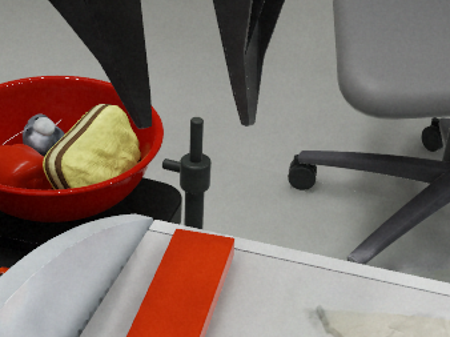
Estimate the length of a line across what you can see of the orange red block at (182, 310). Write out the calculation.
Actual size ≈ 3.1 cm
Edge pixels: (144, 297), (210, 321)
Size in pixels = √((210 - 144)² + (321 - 297)²) = 70 px
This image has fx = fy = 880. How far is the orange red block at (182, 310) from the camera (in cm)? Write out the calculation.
Distance from the camera = focal length · actual size / size in pixels = 880 · 3.1 / 70 = 39.0 cm
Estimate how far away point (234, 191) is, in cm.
190.9
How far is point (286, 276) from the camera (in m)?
0.414
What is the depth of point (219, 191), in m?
1.905
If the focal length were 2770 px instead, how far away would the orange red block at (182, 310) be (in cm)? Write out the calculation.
Distance from the camera = focal length · actual size / size in pixels = 2770 · 3.1 / 70 = 122.7 cm
